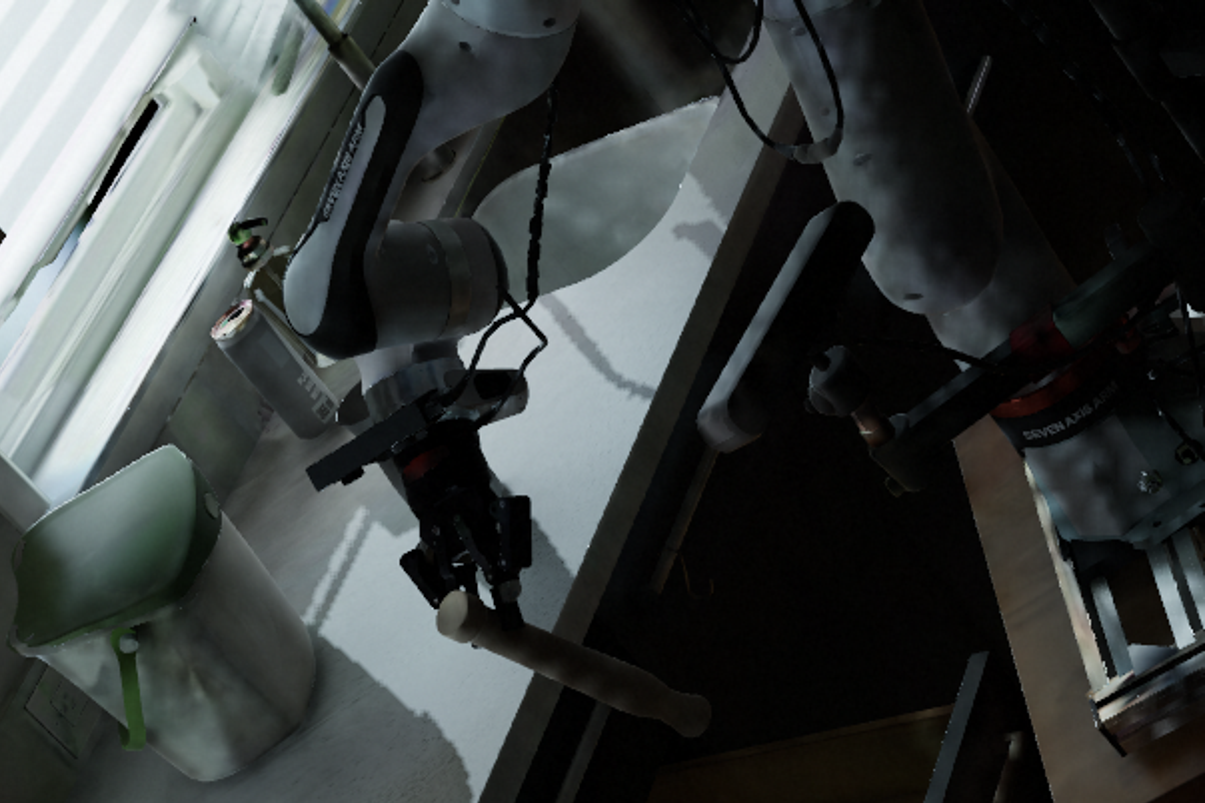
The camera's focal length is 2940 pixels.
physical length of the bin @ (172, 680) (m): 0.32
camera depth of the beverage can @ (304, 414) (m): 3.13
the bin @ (172, 680) camera distance (m): 2.68
the wooden rod range from camera (m): 2.40
